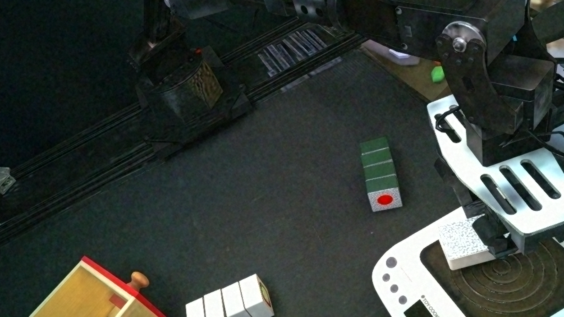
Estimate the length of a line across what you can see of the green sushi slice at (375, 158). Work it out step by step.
Physical size ≈ 3.7 cm
Opposite edges: (361, 163), (391, 154)
Apparent size = √((391 − 361)² + (163 − 154)²) = 31 px
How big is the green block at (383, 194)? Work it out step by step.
Physical size ≈ 4.2 cm
Opposite edges: (380, 177), (387, 209)
Apparent size = √((387 − 380)² + (209 − 177)²) = 33 px
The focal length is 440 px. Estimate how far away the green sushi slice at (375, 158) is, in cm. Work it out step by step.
Depth = focal length × physical size ÷ apparent size = 440 × 3.7 ÷ 31 = 52.5 cm
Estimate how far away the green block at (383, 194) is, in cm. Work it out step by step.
Depth = focal length × physical size ÷ apparent size = 440 × 4.2 ÷ 33 = 56.0 cm
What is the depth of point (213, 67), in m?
0.87
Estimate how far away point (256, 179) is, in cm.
66.1
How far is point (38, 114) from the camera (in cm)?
88.6
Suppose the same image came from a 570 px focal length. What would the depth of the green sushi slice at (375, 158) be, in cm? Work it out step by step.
Depth = focal length × physical size ÷ apparent size = 570 × 3.7 ÷ 31 = 68.0 cm
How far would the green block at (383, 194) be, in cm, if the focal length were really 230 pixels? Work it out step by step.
Depth = focal length × physical size ÷ apparent size = 230 × 4.2 ÷ 33 = 29.3 cm
